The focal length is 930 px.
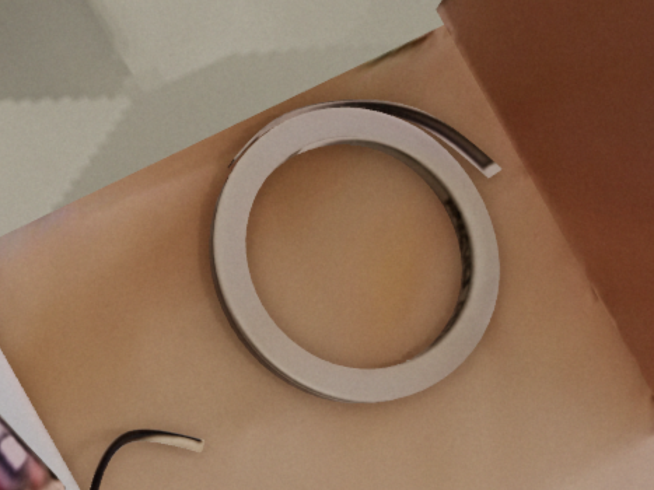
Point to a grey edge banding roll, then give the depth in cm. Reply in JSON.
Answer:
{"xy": [297, 371], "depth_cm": 68.3}

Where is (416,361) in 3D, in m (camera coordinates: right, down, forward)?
(0.068, 0.090, 0.716)

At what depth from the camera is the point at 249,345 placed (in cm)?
68.1

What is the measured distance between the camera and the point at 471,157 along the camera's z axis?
789 millimetres

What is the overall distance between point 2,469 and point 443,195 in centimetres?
41.2

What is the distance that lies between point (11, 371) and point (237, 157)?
0.770ft

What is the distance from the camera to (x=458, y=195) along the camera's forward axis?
0.764 meters

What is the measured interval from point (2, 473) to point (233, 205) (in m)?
0.269

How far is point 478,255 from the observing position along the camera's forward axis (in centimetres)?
75.7

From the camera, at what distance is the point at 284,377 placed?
26.95 inches

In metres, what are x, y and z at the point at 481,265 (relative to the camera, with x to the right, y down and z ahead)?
(0.122, 0.017, 0.756)

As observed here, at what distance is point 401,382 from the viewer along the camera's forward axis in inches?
27.87

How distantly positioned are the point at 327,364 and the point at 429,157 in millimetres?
192

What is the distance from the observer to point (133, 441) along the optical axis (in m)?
0.620

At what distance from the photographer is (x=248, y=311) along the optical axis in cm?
68.2
